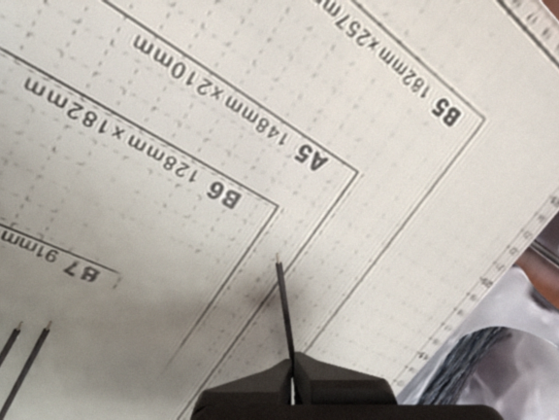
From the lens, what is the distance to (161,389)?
198 millimetres

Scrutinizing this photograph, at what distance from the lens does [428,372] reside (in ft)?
0.787

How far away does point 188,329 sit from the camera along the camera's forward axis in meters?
0.188

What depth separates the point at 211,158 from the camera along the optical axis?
16.0 cm

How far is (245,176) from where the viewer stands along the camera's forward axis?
16.6cm

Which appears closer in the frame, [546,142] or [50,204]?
[50,204]

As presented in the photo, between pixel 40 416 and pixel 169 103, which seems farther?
pixel 40 416

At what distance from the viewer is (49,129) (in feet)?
0.474

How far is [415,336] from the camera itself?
0.221 metres

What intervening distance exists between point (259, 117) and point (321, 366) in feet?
0.284

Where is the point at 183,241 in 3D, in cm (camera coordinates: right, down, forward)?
(-3.7, 1.2, 17.1)

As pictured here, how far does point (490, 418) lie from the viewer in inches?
3.66

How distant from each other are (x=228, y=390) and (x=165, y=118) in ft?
0.298

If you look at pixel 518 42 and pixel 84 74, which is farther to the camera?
pixel 518 42

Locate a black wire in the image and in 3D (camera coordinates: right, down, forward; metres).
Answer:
[281, 294], at (0.001, 0.030, 0.159)

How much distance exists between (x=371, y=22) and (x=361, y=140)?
0.042 metres

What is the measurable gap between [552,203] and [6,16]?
0.230 m

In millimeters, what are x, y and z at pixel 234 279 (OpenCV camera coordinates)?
(-19, 29, 183)
